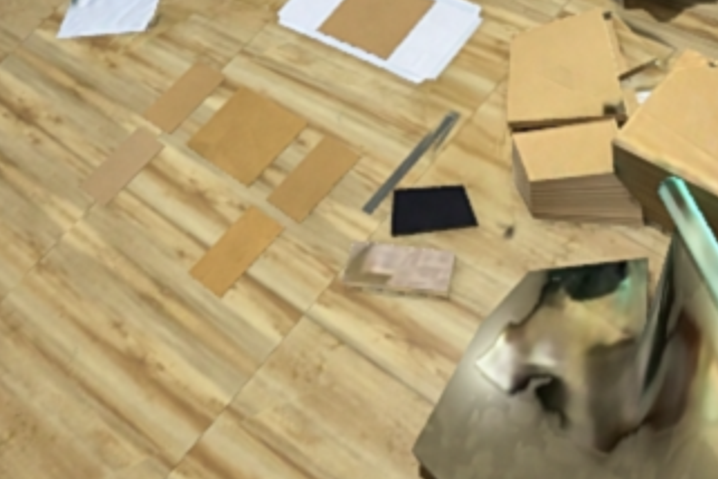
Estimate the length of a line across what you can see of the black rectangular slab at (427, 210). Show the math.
Real span: about 15.4 cm
Edges: (391, 213), (471, 207)
Span in pixels = sqrt((471 - 391)^2 + (213 - 207)^2) = 80 px
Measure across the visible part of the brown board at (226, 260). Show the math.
Real span: about 19.1 cm
Edges: (203, 286), (268, 216)
Span in pixels = sqrt((268 - 203)^2 + (286 - 216)^2) = 96 px
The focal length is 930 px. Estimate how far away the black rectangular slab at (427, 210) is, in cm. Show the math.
Distance = focal length * real span / span in pixels = 930 * 15.4 / 80 = 179.0 cm
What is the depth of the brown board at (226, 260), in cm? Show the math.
Distance = focal length * real span / span in pixels = 930 * 19.1 / 96 = 185.0 cm
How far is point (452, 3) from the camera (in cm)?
206.4
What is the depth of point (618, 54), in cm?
183.4
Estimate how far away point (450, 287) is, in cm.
169.0
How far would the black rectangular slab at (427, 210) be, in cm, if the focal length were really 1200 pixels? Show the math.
Distance = focal length * real span / span in pixels = 1200 * 15.4 / 80 = 231.0 cm
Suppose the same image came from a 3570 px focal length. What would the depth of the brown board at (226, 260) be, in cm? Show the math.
Distance = focal length * real span / span in pixels = 3570 * 19.1 / 96 = 710.3 cm
